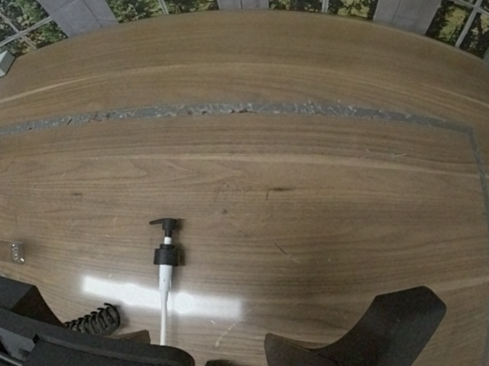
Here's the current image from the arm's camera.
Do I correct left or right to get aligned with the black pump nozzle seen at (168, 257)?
left
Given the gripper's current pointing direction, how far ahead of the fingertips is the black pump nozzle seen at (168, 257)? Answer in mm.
131 millimetres
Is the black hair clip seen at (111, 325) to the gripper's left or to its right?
left
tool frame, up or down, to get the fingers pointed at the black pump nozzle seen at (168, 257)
down
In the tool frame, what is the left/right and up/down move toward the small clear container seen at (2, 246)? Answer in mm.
314 millimetres to the left, 34 millimetres down
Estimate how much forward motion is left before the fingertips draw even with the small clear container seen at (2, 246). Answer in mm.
139 millimetres
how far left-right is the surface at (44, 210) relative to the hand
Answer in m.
0.268 metres to the left
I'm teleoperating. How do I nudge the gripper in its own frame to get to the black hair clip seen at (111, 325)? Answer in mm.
119 millimetres to the left, 99 millimetres down, 91 millimetres forward
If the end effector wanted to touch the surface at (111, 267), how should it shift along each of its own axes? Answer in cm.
13.1 centimetres to the left, 5.6 centimetres down, 15.5 centimetres forward
